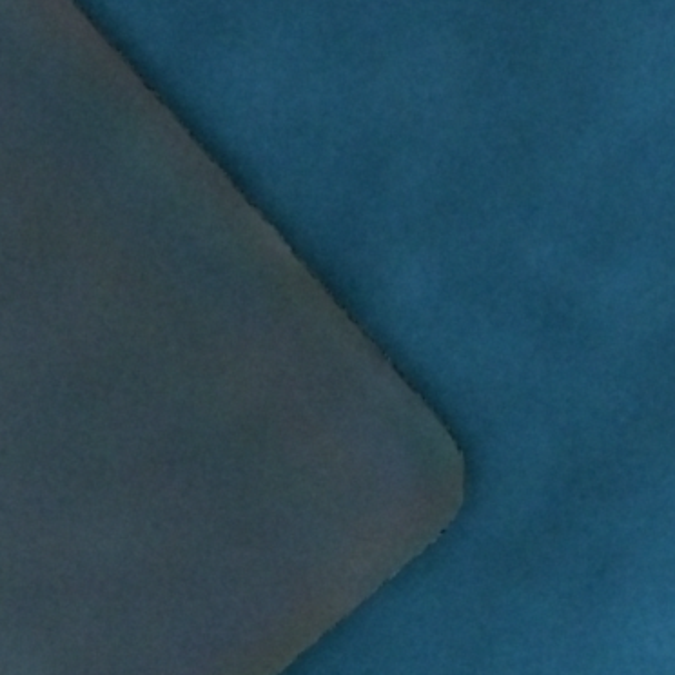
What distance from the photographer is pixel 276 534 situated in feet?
0.617

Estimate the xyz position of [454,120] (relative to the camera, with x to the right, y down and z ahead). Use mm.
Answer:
(16, -30, 181)

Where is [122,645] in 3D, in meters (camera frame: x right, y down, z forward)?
(-0.032, 0.046, 0.192)

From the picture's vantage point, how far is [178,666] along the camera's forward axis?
0.192 metres

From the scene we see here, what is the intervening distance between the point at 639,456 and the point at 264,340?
57 mm

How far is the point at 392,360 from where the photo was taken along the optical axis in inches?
7.33

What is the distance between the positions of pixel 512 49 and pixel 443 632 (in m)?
0.085

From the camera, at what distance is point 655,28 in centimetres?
17.8

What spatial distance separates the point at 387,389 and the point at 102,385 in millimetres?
41

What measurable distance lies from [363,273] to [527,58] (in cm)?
3.7

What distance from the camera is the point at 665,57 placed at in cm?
17.8

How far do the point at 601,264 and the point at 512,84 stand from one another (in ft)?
0.092

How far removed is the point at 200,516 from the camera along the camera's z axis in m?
0.188

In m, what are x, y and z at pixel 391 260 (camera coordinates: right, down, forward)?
(0.008, -0.011, 0.184)

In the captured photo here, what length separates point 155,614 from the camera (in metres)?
0.191

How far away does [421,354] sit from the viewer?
0.186m

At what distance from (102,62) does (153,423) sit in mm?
51

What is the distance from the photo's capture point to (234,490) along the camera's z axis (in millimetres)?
187
